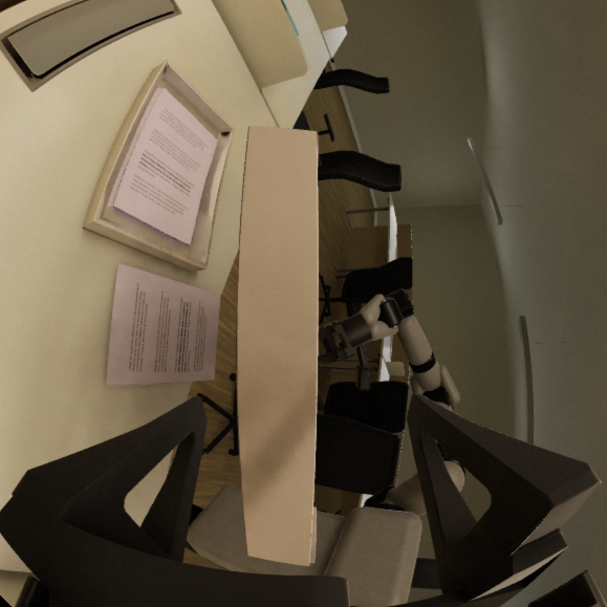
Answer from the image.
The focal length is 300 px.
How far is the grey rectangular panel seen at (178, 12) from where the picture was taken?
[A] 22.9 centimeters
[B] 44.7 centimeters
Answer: [B] 44.7 centimeters
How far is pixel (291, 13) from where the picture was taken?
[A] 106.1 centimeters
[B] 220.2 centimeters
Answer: [A] 106.1 centimeters
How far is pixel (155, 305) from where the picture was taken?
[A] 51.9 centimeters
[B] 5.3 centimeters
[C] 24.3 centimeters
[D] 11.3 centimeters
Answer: [A] 51.9 centimeters
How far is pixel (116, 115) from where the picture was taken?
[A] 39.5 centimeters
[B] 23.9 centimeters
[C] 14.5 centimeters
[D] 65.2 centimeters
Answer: [A] 39.5 centimeters
